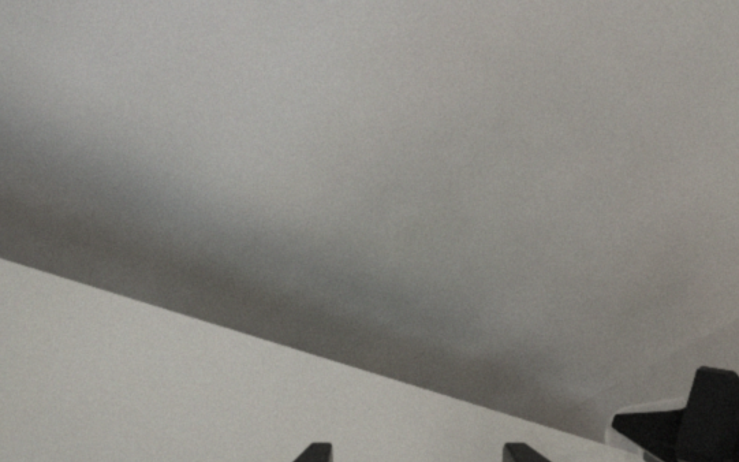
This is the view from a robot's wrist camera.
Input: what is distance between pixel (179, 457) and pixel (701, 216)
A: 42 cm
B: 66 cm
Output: B
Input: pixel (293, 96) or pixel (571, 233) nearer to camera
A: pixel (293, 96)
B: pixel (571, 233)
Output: A
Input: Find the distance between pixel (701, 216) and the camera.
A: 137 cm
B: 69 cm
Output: B
